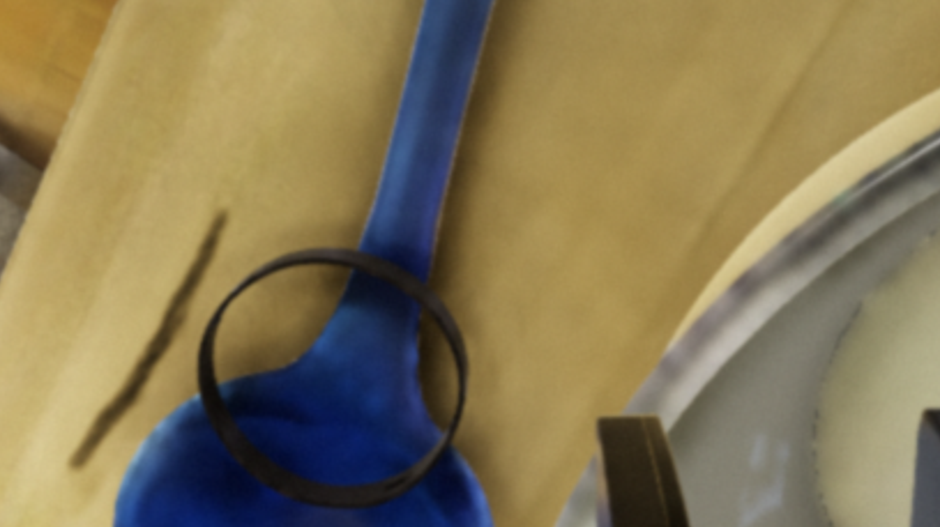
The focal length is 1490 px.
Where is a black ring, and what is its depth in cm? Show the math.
Pixel: (358, 261)
Edges: (262, 482), (405, 269)
Size in the image = √((405 − 262)² + (482 − 269)²) = 257 px
Actual size ≈ 6.0 cm
Depth = focal length × actual size / size in the image = 1490 × 6.0 / 257 = 34.8 cm
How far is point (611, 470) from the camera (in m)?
0.151
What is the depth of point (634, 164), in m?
0.335
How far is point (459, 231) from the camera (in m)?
0.345
